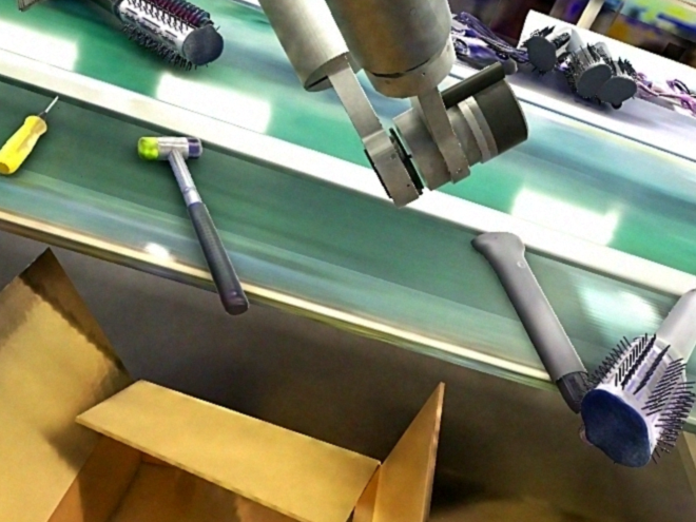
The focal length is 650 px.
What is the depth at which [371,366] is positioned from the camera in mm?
1567

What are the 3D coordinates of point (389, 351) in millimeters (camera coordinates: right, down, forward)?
(103, 224, 1620)

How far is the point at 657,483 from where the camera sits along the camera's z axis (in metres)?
1.567

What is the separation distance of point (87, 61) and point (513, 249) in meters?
0.588

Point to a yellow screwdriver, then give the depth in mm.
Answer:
(21, 141), 648 mm

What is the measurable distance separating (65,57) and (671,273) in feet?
2.757

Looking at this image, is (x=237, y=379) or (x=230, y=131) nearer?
(x=230, y=131)

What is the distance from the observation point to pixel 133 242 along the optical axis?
2.044 feet

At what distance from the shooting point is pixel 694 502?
155.8 cm

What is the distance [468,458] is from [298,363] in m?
0.435

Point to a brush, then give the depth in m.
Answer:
(641, 370), 0.595 m

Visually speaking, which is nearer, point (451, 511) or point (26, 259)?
point (451, 511)

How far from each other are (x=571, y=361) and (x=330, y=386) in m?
0.889

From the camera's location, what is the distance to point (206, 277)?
622 millimetres

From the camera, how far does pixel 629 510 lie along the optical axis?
1482 mm

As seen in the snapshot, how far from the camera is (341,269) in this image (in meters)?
0.684

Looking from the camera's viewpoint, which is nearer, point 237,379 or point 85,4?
point 85,4

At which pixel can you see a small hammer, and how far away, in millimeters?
(161, 147), 709 millimeters

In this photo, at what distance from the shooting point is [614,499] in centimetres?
149.3

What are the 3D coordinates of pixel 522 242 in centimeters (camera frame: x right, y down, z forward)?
(21.4, -2.3, 79.5)
